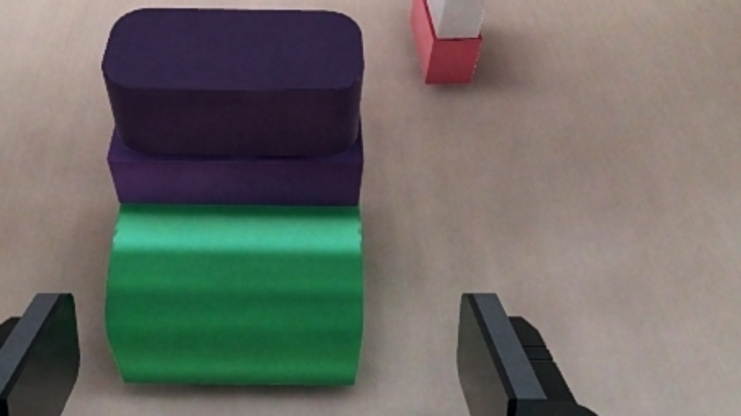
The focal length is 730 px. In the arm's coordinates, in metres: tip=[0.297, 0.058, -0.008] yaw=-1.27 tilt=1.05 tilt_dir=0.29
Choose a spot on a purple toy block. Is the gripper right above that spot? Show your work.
Purple toy block: at (298, 102)
Where the gripper would land: (269, 332)
Error right in the image ≈ 0.007 m
Error up in the image ≈ 0.031 m
Image right, in the arm's axes = (cos(yaw), sin(yaw)) = (cos(-1.27), sin(-1.27)) = (0.296, -0.955)
Image up, in the arm's axes = (-sin(yaw), cos(yaw)) = (0.955, 0.296)
Move = error right × image right + error up × image up = 0.007 × (0.296, -0.955) + 0.031 × (0.955, 0.296) = (0.032, 0.002) m
Goal = tip + move = (0.297, 0.058) + (0.032, 0.002) = (0.329, 0.060) m
Length of the move = √(0.032² + 0.002²) = 0.032 m
Lined up (within 0.02 m)? 0.032 ≥ 0.02, so no
